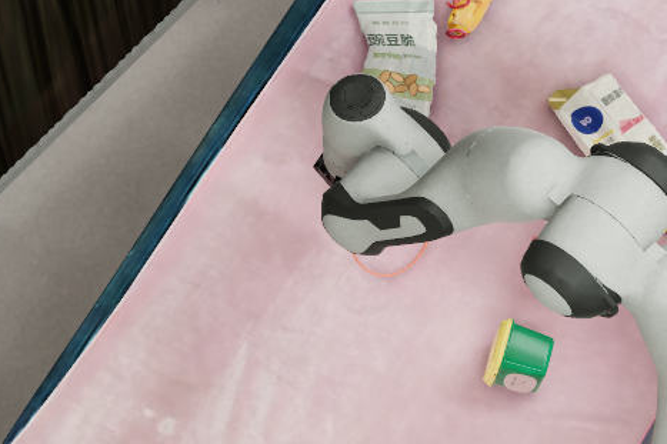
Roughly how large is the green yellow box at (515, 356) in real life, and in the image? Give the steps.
True size ≈ 8.1 cm
Opposite edges: (490, 349), (548, 365)
Apparent size = √((548 - 490)² + (365 - 349)²) = 60 px
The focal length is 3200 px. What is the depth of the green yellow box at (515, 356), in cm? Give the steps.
Distance from the camera = focal length × true size / apparent size = 3200 × 8.1 / 60 = 432.0 cm
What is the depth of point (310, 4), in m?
4.41
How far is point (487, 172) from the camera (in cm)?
360.9
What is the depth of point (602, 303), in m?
3.54
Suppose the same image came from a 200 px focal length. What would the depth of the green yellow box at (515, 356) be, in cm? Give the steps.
Distance from the camera = focal length × true size / apparent size = 200 × 8.1 / 60 = 27.0 cm
